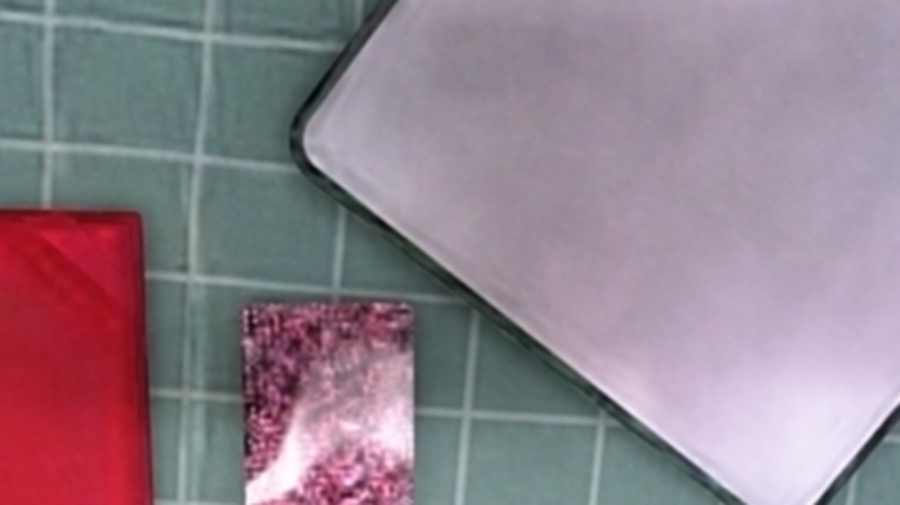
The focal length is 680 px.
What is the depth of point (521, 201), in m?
0.222
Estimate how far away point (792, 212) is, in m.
0.227
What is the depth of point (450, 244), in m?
0.222
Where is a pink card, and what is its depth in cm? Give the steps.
Position in the image: (332, 370)
Endpoints: (244, 429), (413, 429)
Apparent span = 413 - 244 = 169 px
Real span ≈ 5.7 cm
Depth = focal length * real span / apparent span = 680 * 5.7 / 169 = 22.9 cm
